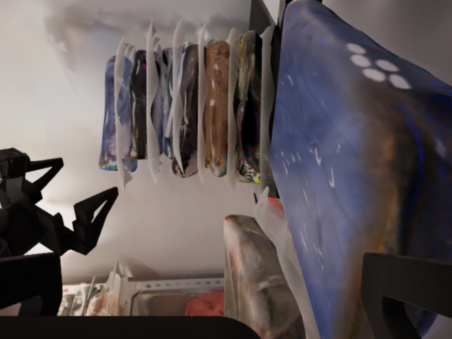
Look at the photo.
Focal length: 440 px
How far to go forward till I'm level with the bagged brown garment at pixel (221, 104)?
[1] 44.2 cm
[2] 93.3 cm
[1] 44.2 cm
Find: distance between gripper tips and the point at (391, 251).
[1] 5.0 cm
[2] 7.9 cm
[3] 3.1 cm
[2] 7.9 cm
what depth is the point at (296, 248) at
[1] 29.1 cm
[2] 13.3 cm
[1] 29.1 cm
I need to line up with the bagged brown garment at pixel (221, 104). How far sideways? Report lengths in centimetres.
right 1.6 cm
Does the robot need to move its hand up or down, as its camera sees things, to point at the point at (375, 141)?
[1] up
[2] down
[1] up
Tell me the sideways offset of the point at (296, 248) relative to the end effector.
[1] left 5.8 cm
[2] right 5.8 cm
[2] right 5.8 cm
Before grasping the point at (375, 141), does the gripper need to go left?
[1] No
[2] Yes
[1] No
how far ahead of the gripper tips is the point at (375, 141) along its axis
[1] 25.9 cm
[2] 12.3 cm
[3] 2.7 cm
[4] 5.8 cm
[4] 5.8 cm
